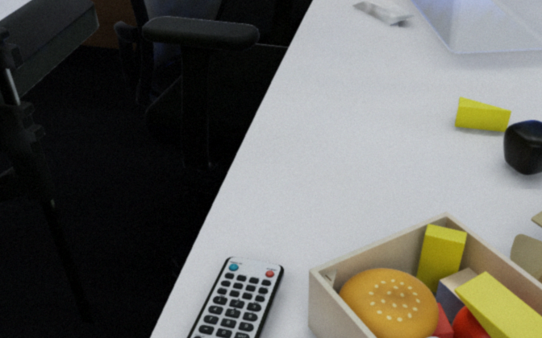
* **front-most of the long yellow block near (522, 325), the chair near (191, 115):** long yellow block
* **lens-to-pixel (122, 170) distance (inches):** 77.0
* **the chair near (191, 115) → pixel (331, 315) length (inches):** 30.7
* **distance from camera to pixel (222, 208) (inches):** 22.2
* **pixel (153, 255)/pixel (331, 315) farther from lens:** pixel (153, 255)
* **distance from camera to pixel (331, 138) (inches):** 26.3
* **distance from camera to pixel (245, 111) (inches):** 49.4
